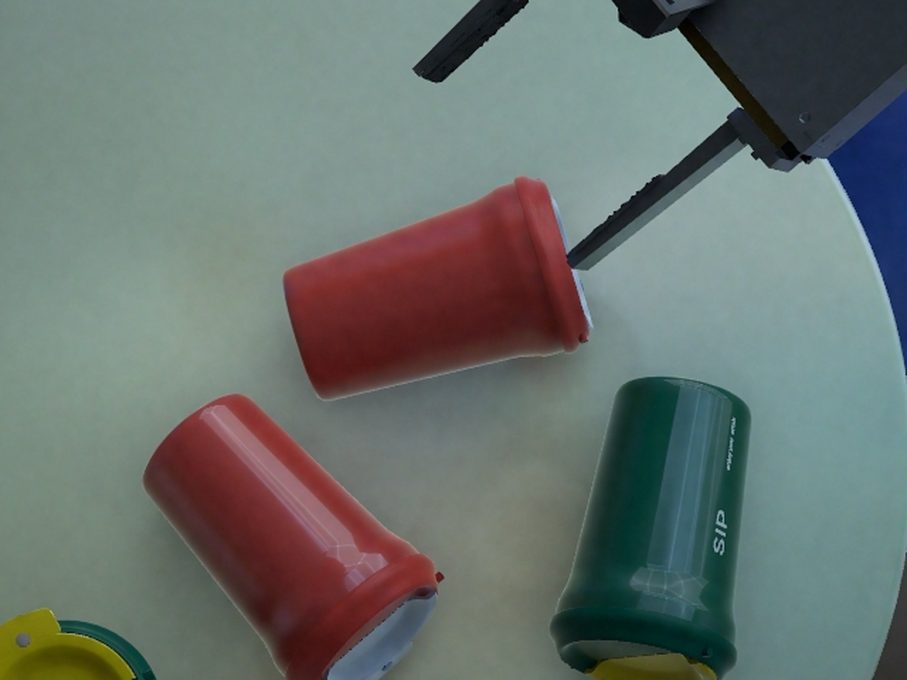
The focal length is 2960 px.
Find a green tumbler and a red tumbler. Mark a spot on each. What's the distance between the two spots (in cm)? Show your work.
Green tumbler: at (690, 444), depth ~ 138.2 cm
Red tumbler: at (356, 316), depth ~ 139.5 cm
Difference across the image ~ 16.8 cm
Depth difference = 139.5 - 138.2 = 1.3 cm
Distance = sqrt(difference across the image**2 + depth difference**2) = sqrt(16.8**2 + 1.3**2) = 16.9 cm
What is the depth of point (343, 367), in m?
1.403
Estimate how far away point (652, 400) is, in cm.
139.4
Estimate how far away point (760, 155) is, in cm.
117.0
